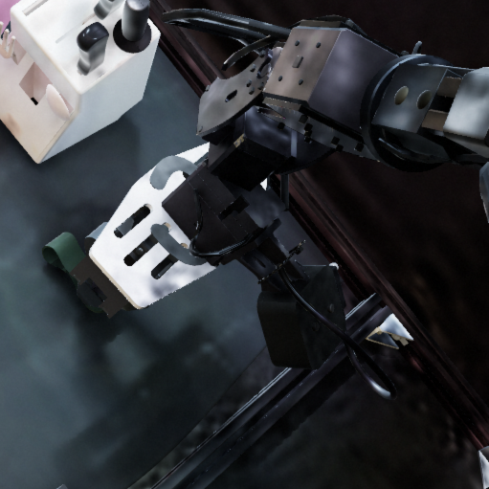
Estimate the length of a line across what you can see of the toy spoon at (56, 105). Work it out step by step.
True size ≈ 2.4 cm
Opposite edges: (46, 88), (66, 120)
Size in the image = √((66 − 46)² + (120 − 88)²) = 38 px
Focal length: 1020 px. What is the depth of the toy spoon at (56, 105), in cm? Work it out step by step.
Depth = focal length × true size ÷ size in the image = 1020 × 2.4 ÷ 38 = 64.4 cm
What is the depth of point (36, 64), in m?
0.66
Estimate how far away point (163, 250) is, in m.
0.56
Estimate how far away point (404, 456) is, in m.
0.75
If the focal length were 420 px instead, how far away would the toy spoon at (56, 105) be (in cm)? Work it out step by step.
Depth = focal length × true size ÷ size in the image = 420 × 2.4 ÷ 38 = 26.5 cm
